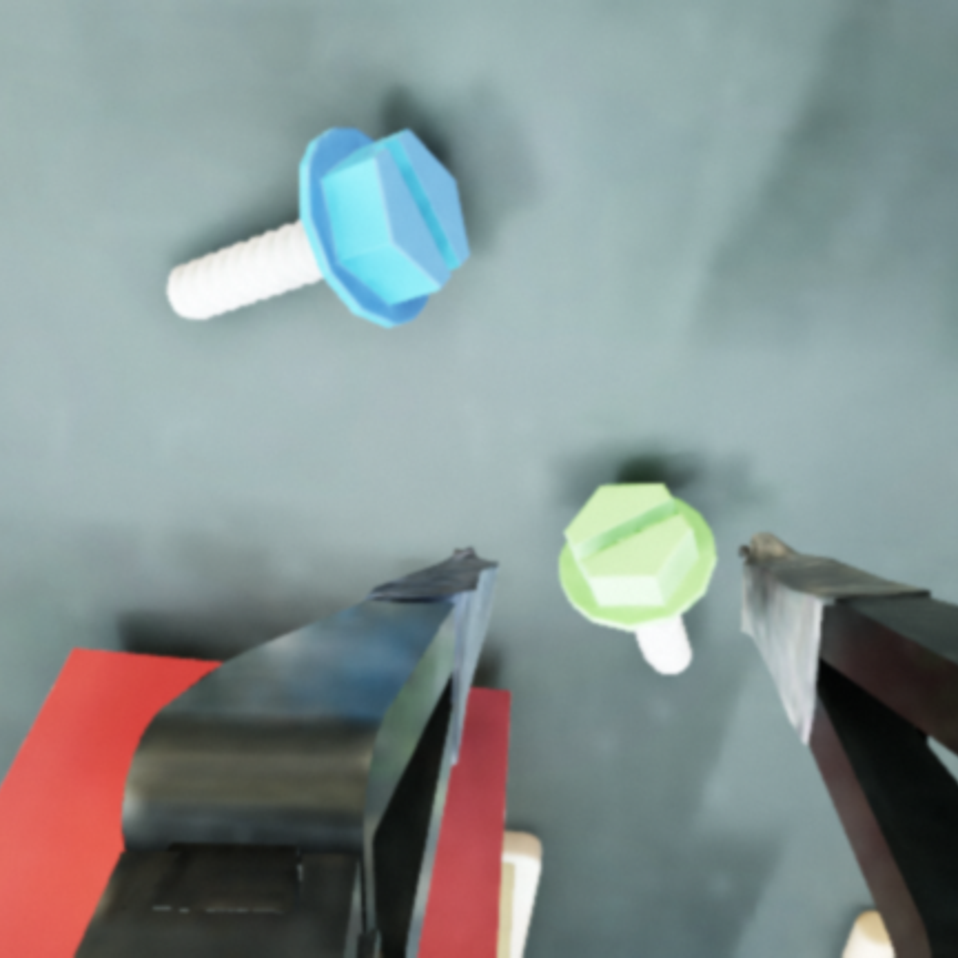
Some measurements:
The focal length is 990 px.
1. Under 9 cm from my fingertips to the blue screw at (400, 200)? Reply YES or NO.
YES.
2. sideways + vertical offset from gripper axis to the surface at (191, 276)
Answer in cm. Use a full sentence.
To line the gripper up with the surface at (191, 276) in its own frame, it should move 7.8 cm left and 3.3 cm up.
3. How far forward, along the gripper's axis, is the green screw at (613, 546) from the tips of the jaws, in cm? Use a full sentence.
Depth-wise, along the approach, the green screw at (613, 546) lies in front of the fingers by 4.2 cm.
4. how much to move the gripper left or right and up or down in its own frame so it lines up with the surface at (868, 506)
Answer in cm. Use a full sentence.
The in-plane displacement from the gripper axis to the surface at (868, 506) amounts to 6.5 cm right and 2.6 cm down.
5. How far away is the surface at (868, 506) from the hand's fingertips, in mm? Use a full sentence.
The straight-line distance between the gripper tips and the surface at (868, 506) is 96 mm.
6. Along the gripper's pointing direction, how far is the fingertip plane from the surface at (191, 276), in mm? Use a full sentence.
For the fingertips to be even with the surface at (191, 276), the arm must advance 50 mm.
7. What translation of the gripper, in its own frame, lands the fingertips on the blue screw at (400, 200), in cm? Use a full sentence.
The fingertips will meet the blue screw at (400, 200) after a gripper-frame move of 3.5 cm left, 5.2 cm up and 2.8 cm forward.
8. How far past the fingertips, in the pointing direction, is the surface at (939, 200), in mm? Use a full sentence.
Along where the gripper points, the separation between its tips and the surface at (939, 200) is 53 mm.
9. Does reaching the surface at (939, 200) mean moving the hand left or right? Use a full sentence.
The lateral correction needed for the surface at (939, 200) is to the right.
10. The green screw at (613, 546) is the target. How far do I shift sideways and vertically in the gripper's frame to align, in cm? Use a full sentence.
Aligning the claw with the green screw at (613, 546) in the end effector's frame takes 0.4 cm right and 2.3 cm down.
